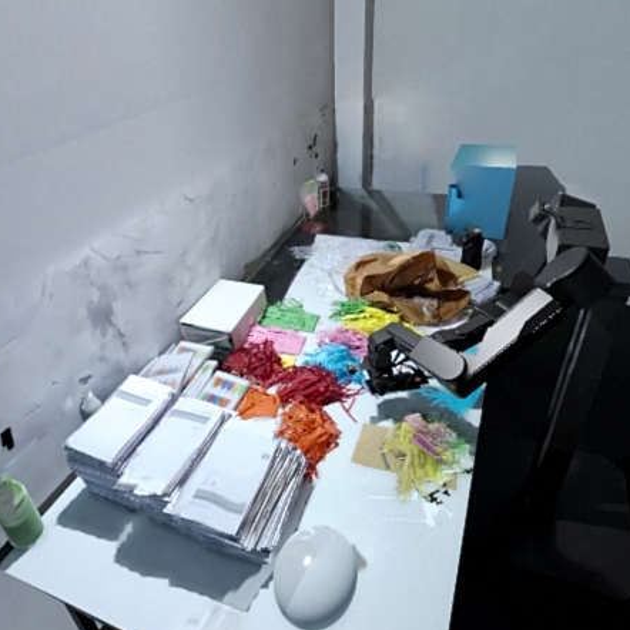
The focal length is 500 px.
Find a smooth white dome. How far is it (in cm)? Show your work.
Pixel: (325, 595)
Edge pixels: (273, 577), (357, 577)
Apparent size = 357 - 273 = 84 px
Actual size ≈ 19.4 cm
Depth = focal length · actual size / apparent size = 500 · 19.4 / 84 = 115.5 cm
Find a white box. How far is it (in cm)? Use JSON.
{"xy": [218, 318], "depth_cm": 198.8}
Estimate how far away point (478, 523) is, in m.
1.82
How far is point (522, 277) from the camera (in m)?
1.62
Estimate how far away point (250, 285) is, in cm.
218.2
